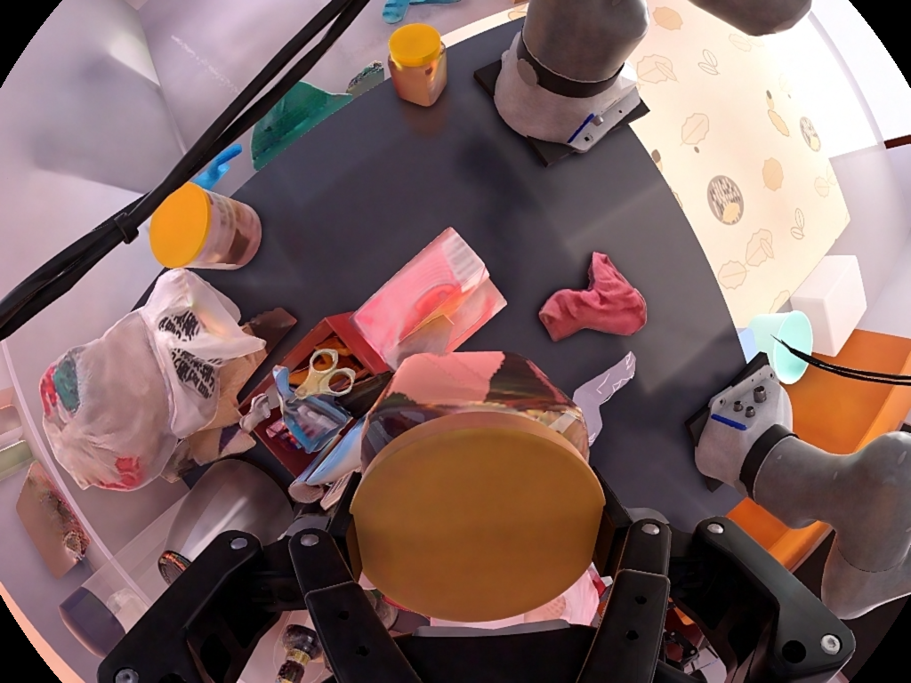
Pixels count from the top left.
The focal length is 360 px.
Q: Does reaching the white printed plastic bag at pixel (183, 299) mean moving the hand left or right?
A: left
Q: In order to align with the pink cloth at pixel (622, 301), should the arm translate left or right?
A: right
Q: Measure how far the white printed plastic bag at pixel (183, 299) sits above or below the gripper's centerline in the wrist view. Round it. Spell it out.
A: three inches up
